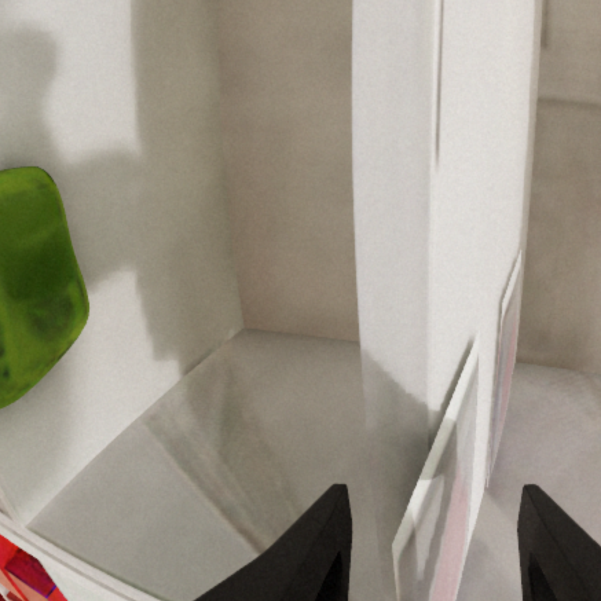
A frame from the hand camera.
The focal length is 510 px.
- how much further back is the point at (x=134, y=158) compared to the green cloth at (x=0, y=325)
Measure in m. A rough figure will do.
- ~0.11 metres
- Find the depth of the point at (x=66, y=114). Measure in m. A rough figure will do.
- ~0.28 metres
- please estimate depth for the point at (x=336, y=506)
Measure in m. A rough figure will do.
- ~0.09 metres
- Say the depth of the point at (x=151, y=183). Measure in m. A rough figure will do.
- ~0.36 metres
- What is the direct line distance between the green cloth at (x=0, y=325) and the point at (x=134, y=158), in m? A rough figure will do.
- ~0.16 metres
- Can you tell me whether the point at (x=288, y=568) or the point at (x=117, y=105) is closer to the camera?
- the point at (x=288, y=568)
